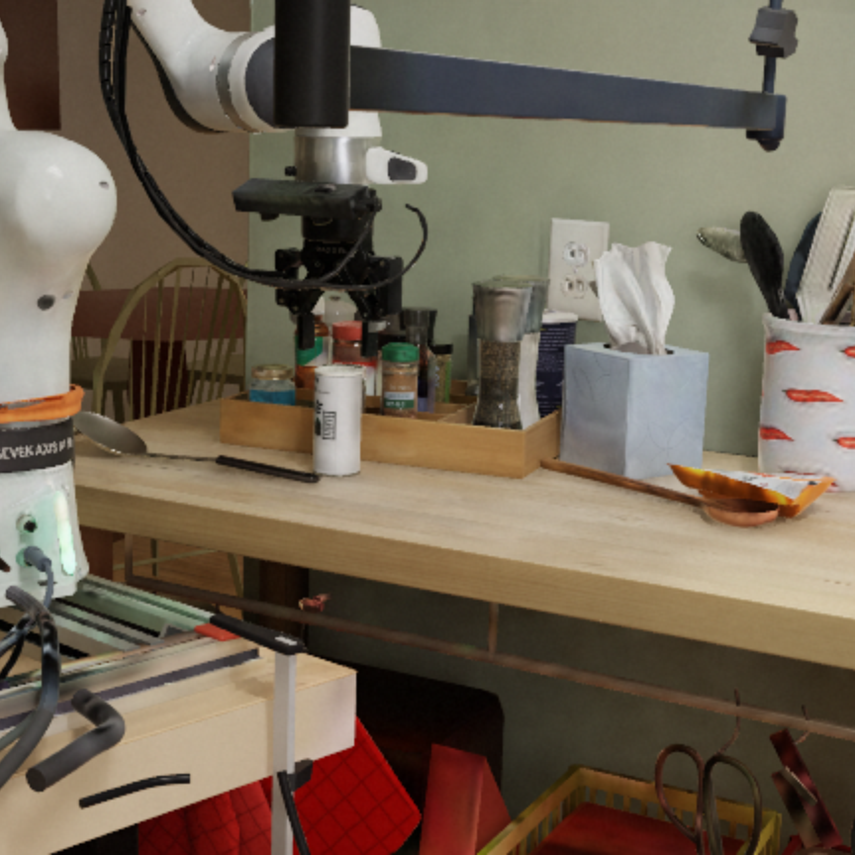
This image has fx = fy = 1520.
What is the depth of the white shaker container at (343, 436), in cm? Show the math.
Actual span ≈ 11.5 cm
Edges: (335, 476), (338, 366)
Apparent span = √((338 - 335)² + (476 - 366)²) = 110 px
Distance from the camera = focal length × actual span / apparent span = 1520 × 11.5 / 110 = 158.9 cm
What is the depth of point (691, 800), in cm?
171.7
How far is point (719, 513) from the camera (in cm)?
143.6
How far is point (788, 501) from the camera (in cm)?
143.6
